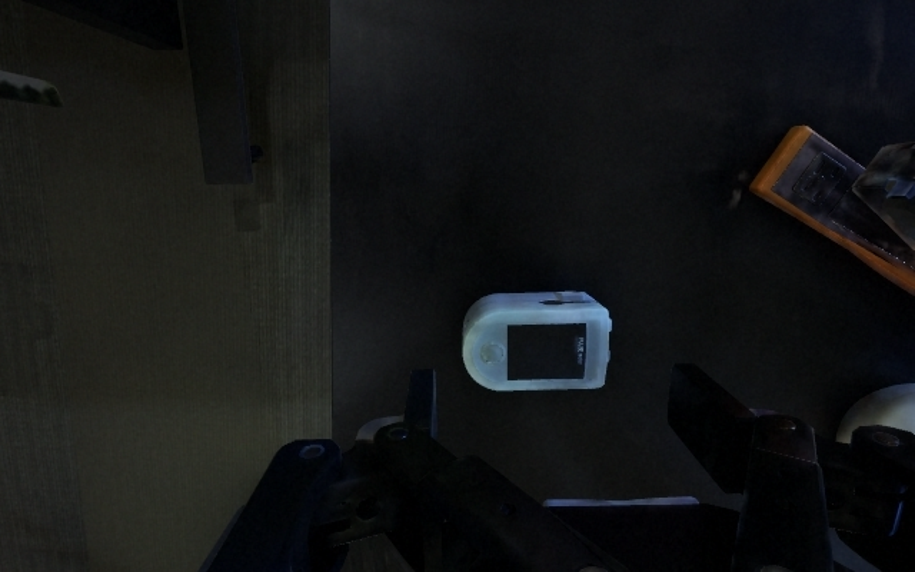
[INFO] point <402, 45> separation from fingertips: 14.8 cm
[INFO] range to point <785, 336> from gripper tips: 14.4 cm
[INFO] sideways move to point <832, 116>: 13.2 cm to the right
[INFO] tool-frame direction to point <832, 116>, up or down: up
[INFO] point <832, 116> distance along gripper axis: 6.5 cm
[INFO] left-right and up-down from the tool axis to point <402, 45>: 5.3 cm to the left, then 12.1 cm up
